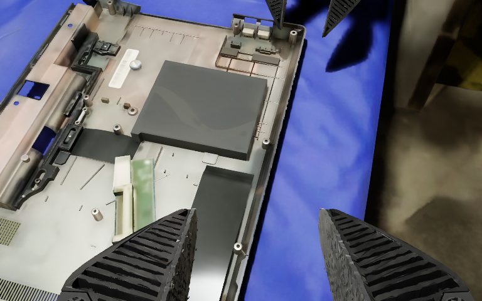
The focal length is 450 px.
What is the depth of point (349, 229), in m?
0.14
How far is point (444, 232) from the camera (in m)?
1.14
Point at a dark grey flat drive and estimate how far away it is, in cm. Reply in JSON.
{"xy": [181, 106], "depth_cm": 39.8}
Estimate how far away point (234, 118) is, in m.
0.39
